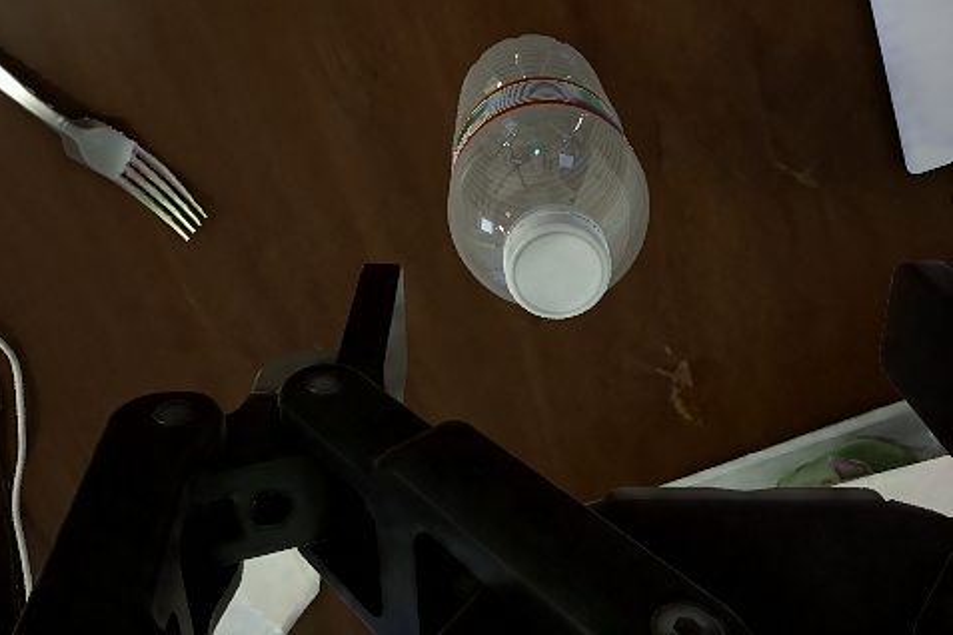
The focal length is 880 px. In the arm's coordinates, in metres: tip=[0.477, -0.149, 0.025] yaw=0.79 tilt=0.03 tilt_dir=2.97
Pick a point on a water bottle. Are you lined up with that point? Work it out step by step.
Water bottle: pixel (558, 134)
Going straight down, the gripper lands at: (585, 147)
Offset right in the picture ≈ -0.008 m
Offset up in the picture ≈ 0.002 m
Picture right, in the arm's axes = (cos(yaw), sin(yaw)) = (cos(0.79), sin(0.79)) = (0.704, 0.710)
Picture up, in the arm's axes = (-sin(yaw), cos(yaw)) = (-0.710, 0.704)
Move = offset right × picture right + offset up × picture up = -0.008 × (0.704, 0.710) + 0.002 × (-0.710, 0.704) = (-0.007, -0.004) m
New position = tip + move = (0.477, -0.149) + (-0.007, -0.004) = (0.470, -0.153) m
Length of the move = √((-0.007)² + (-0.004)²) = 0.008 m
Lined up (within 0.02 m)? 0.008 < 0.02, so yes
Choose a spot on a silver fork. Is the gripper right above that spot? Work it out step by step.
Silver fork: pixel (104, 148)
Going straight down, the gripper lands at: (585, 147)
Offset right in the picture ≈ -0.213 m
Offset up in the picture ≈ -0.046 m
Picture right, in the arm's axes = (cos(yaw), sin(yaw)) = (cos(0.79), sin(0.79)) = (0.704, 0.710)
Picture up, in the arm's axes = (-sin(yaw), cos(yaw)) = (-0.710, 0.704)
Move = offset right × picture right + offset up × picture up = -0.213 × (0.704, 0.710) + (-0.046) × (-0.710, 0.704) = (-0.117, -0.184) m
New position = tip + move = (0.477, -0.149) + (-0.117, -0.184) = (0.360, -0.333) m
Length of the move = √((-0.117)² + (-0.184)²) = 0.218 m
Lined up (within 0.02 m)? 0.218 ≥ 0.02, so no
